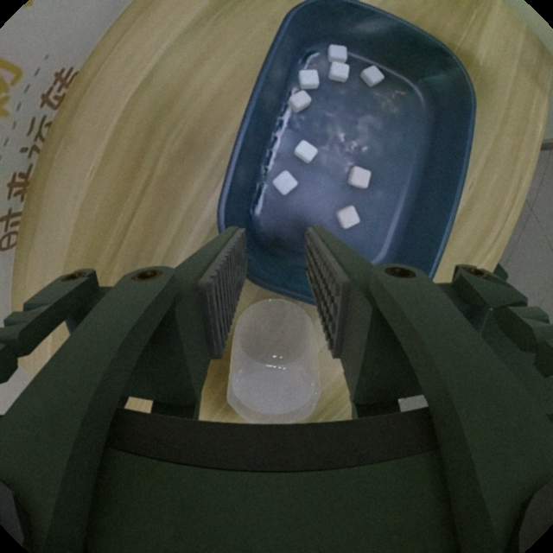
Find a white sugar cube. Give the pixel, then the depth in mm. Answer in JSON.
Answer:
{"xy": [296, 99], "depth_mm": 175}

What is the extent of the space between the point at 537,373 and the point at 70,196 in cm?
64.8

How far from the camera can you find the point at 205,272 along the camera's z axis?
0.061 meters

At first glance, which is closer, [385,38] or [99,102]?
[385,38]

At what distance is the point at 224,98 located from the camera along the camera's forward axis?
19.1 centimetres

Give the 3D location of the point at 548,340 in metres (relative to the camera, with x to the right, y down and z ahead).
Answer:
(0.036, 0.008, 0.019)

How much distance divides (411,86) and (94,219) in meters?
0.353

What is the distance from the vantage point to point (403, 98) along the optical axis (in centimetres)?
18.3

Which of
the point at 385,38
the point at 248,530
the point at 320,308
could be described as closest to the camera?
the point at 248,530

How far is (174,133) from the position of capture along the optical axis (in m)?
0.199

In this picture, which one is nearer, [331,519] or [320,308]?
[331,519]

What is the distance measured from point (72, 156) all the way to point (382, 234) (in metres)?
0.341

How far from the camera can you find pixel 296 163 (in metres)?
0.206

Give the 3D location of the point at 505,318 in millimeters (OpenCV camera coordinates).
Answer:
(36, 7, 29)

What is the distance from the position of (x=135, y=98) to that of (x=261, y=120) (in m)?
0.148

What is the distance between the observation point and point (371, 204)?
21.5 centimetres

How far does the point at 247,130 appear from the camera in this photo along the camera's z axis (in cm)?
14.5

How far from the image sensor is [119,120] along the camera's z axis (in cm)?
19.2

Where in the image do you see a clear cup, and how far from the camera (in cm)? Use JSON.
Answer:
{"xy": [279, 364], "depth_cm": 15.6}
